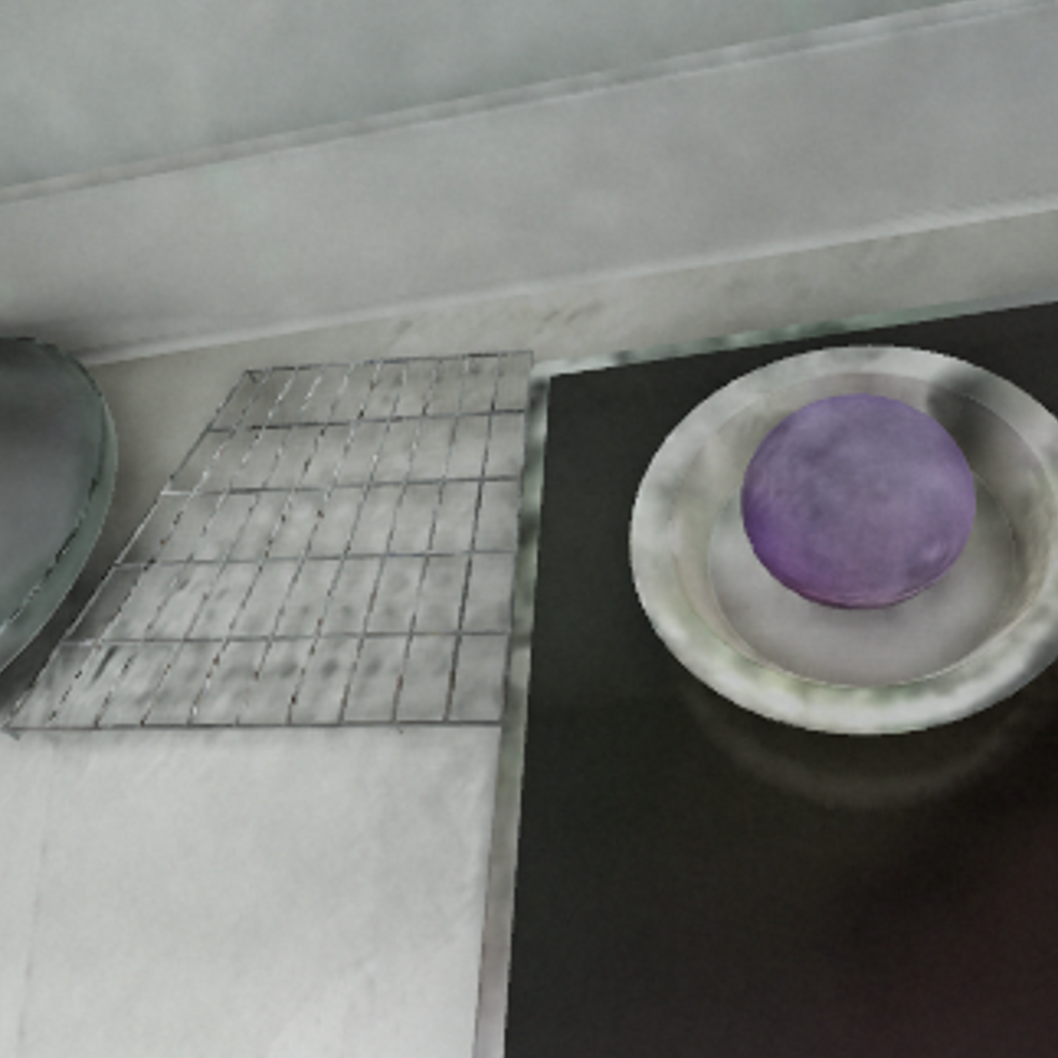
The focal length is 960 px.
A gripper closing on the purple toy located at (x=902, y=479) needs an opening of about 7.8 centimetres.
